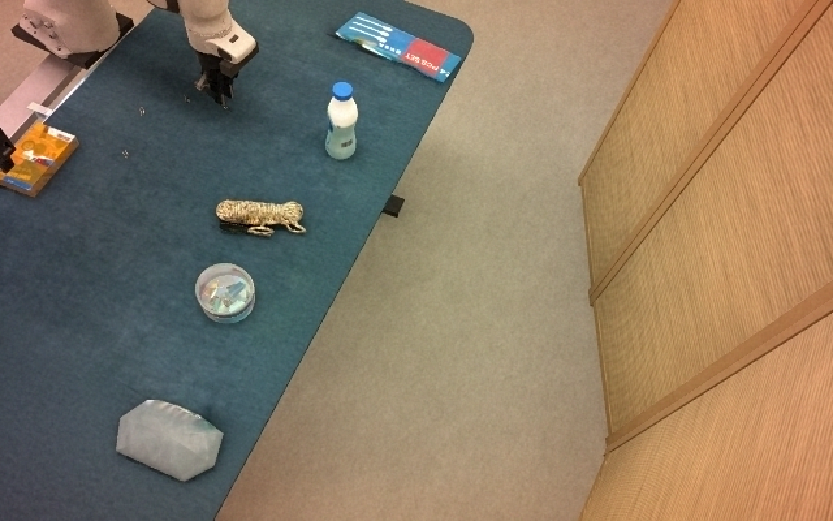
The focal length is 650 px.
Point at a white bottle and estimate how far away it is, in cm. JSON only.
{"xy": [342, 124], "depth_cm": 133.1}
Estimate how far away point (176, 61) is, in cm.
152.0
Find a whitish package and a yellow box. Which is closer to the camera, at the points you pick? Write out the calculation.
Whitish package: at (155, 444), depth: about 107.0 cm
Yellow box: at (37, 149), depth: about 133.2 cm
Comparison: 107.0 < 133.2
Closer: whitish package
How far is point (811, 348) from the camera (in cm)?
103.6
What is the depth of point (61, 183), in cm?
133.0
